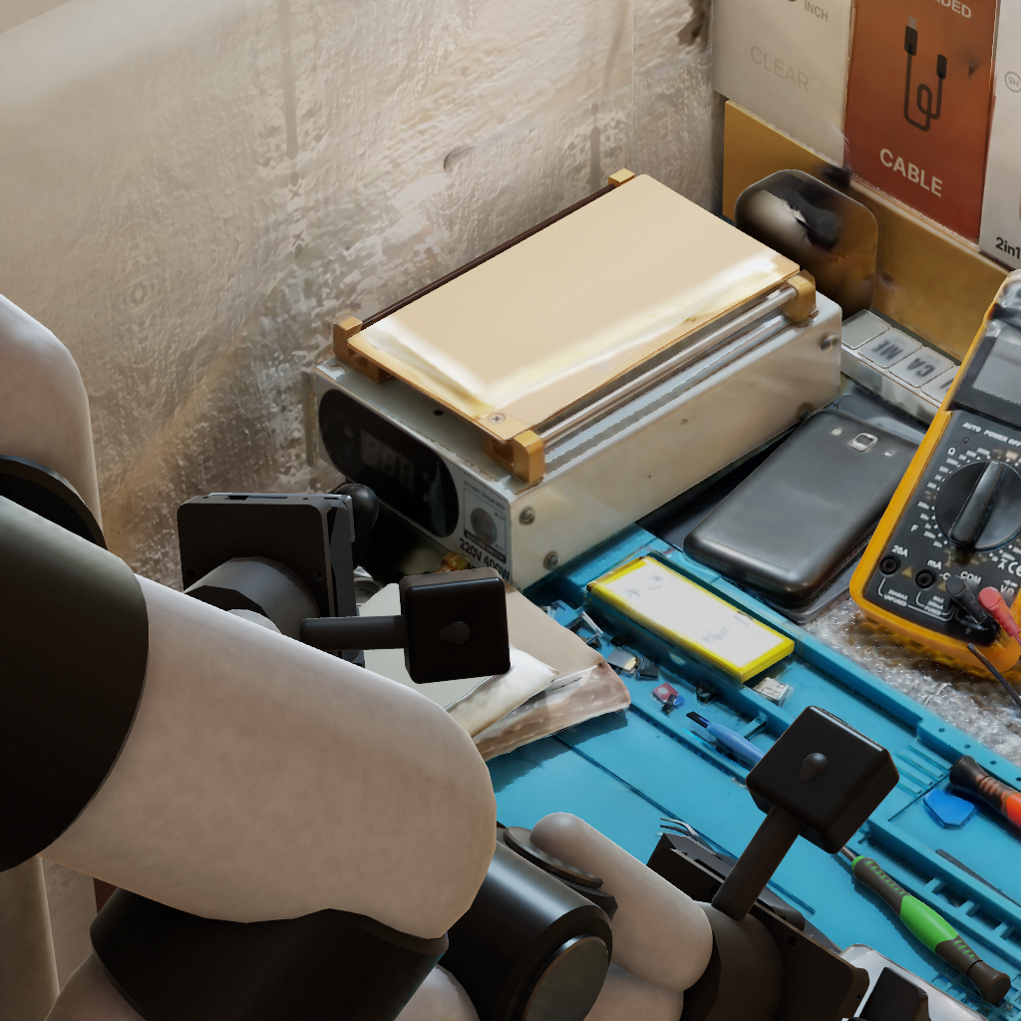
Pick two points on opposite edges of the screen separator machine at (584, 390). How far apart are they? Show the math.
Actual size ≈ 15.5 cm
Edge pixels: (497, 246), (656, 508)
Apparent size = √((656 - 497)² + (508 - 246)²) = 306 px
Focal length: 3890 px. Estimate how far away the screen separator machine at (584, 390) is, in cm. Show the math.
Distance = focal length · actual size / apparent size = 3890 · 15.5 / 306 = 197.0 cm
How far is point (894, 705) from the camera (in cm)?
177.7
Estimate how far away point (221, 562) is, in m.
1.633
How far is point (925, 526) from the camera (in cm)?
181.4
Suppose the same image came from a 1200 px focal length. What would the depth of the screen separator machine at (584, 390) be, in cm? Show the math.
Distance = focal length · actual size / apparent size = 1200 · 15.5 / 306 = 60.8 cm
